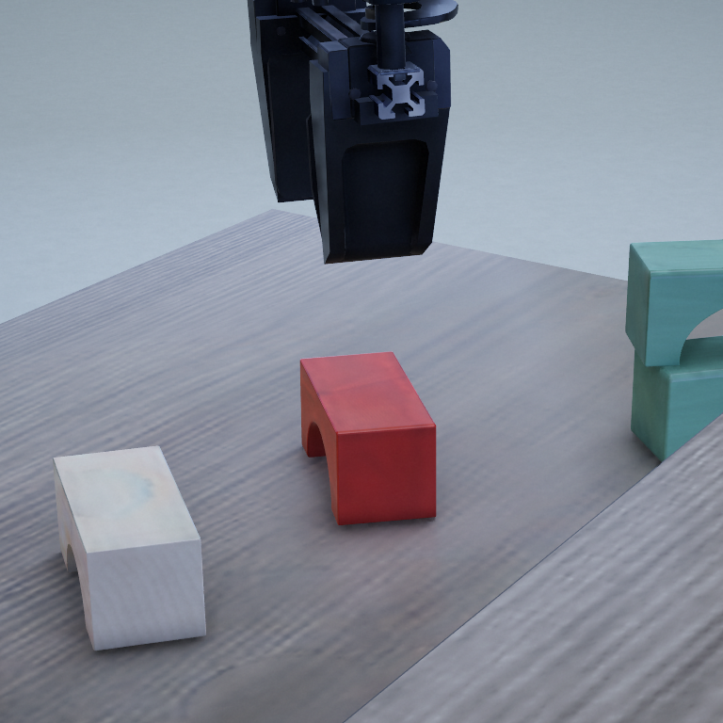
The estimated depth of the green arch block at <660, 301> from the camera is 63.7 cm.
The camera sees the point at <372, 170> at a depth of 47.1 cm.
The distance between the camera and the point at <515, 489> comes out to 63.6 cm.
Seen from the camera, the red arch block at <377, 409> lies at a depth of 61.7 cm.
The camera is separated from the natural wood arch block at <142, 560> by 53.9 cm.
